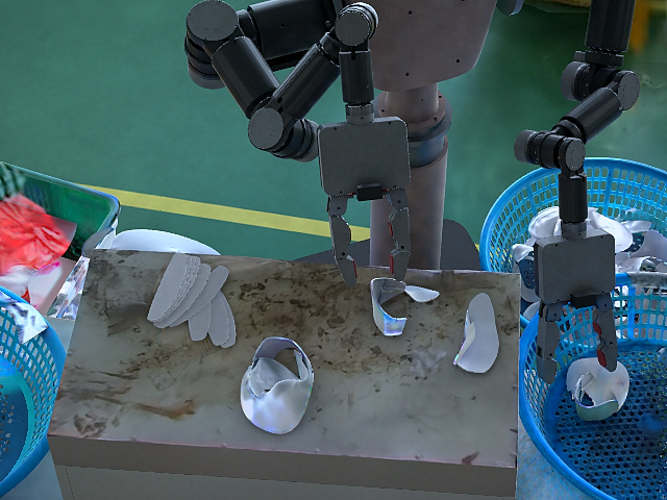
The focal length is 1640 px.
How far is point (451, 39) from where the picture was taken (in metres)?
3.03

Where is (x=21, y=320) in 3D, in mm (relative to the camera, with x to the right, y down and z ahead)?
(-575, 130, 3022)

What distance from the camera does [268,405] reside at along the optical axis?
8.612 feet

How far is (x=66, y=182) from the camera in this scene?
159.45 inches

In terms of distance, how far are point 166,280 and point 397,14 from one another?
0.63 meters

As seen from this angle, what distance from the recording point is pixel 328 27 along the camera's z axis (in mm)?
2959

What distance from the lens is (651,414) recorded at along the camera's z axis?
3083 mm

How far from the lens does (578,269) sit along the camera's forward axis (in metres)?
2.96

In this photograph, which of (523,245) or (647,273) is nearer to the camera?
(647,273)

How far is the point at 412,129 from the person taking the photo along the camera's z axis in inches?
127.28

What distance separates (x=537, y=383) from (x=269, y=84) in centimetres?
77.3

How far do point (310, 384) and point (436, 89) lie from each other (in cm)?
81.4

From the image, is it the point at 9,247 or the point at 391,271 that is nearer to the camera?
the point at 391,271

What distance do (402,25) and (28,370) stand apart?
94.3 cm

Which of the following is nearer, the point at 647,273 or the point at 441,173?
the point at 647,273

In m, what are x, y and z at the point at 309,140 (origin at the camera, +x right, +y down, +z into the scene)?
(-0.042, -0.188, 2.803)

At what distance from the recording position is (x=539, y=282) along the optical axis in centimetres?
296.6
